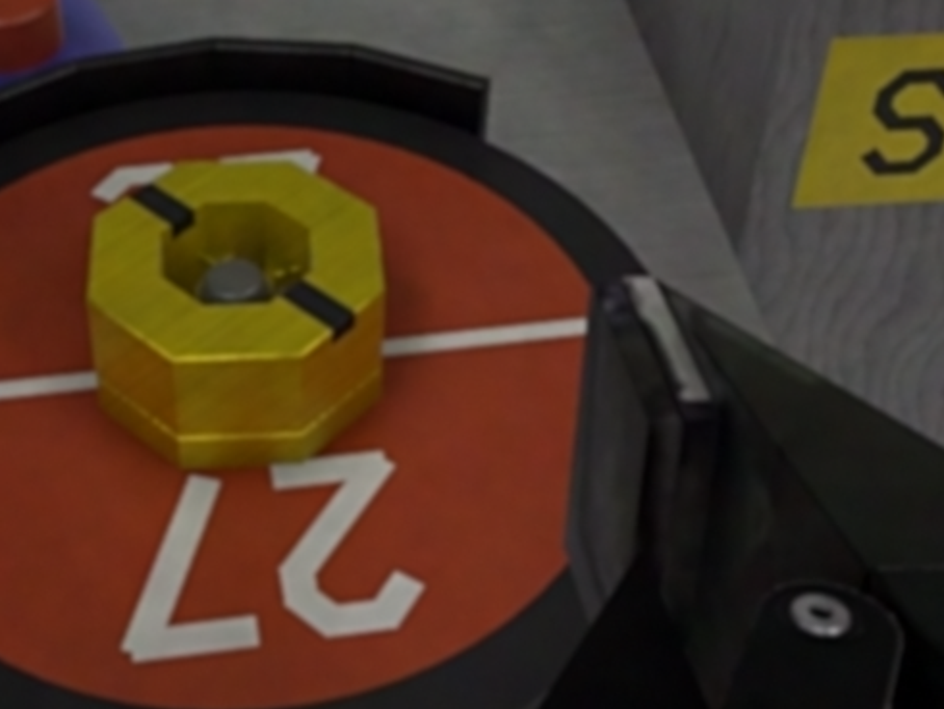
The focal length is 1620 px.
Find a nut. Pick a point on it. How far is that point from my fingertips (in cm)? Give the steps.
Where the fingertips would meet: at (252, 388), depth ≈ 14.5 cm
Nut: at (314, 253), depth ≈ 23.5 cm
Forward = object depth - fingertip depth = 23.5 - 14.5 = 9.0 cm
Right of the fingertips ≈ 0.7 cm
Down from the fingertips ≈ -0.4 cm
Distance = √(forward² + right² + down²) = √(9.0² + 0.7² + (-0.4)²) = 9.0 cm
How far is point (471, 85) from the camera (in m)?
0.295
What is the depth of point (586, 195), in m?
0.407
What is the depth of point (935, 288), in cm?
45.6
